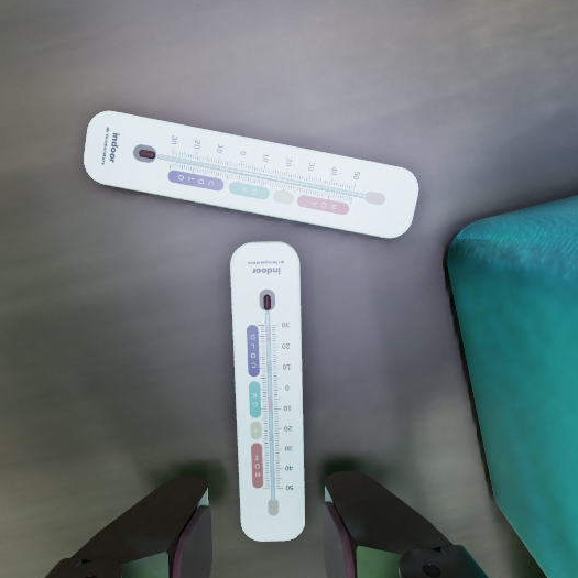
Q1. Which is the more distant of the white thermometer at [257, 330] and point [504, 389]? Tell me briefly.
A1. The white thermometer at [257, 330] is farther.

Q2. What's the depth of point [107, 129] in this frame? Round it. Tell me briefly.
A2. Estimated at 6 inches.

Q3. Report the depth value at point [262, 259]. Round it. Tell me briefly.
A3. Around 7 inches.

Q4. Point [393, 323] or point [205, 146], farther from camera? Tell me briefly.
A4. The farther one is point [393, 323].

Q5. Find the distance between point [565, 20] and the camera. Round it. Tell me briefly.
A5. It's 6 inches away.

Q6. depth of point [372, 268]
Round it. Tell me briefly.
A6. Around 7 inches.

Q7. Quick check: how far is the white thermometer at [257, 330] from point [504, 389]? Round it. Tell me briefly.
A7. They're about 4 inches apart.

